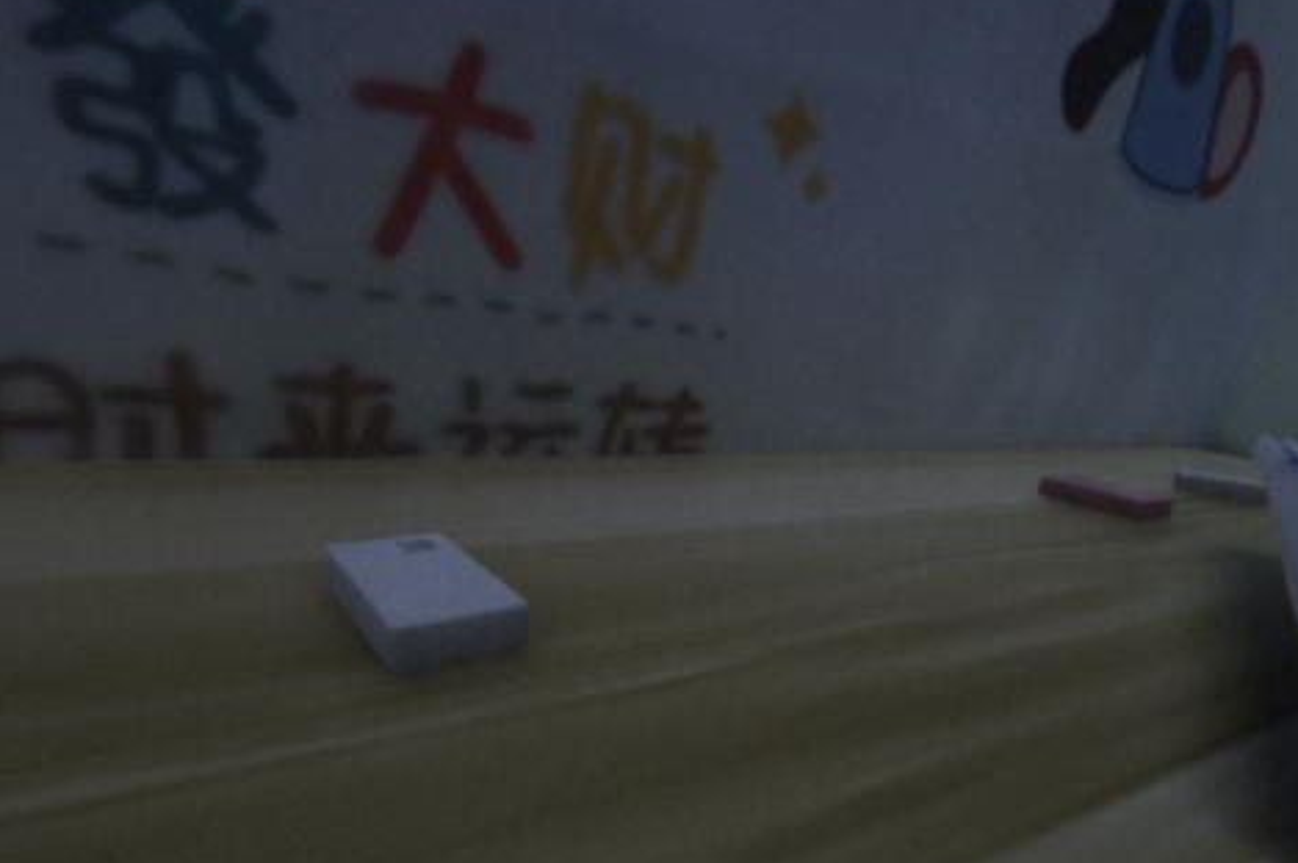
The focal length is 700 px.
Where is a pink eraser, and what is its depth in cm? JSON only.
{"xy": [1144, 502], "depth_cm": 27.0}
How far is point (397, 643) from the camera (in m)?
0.107
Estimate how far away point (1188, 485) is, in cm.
34.8
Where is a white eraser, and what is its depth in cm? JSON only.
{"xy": [422, 576], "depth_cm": 12.7}
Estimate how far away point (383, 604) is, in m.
0.114
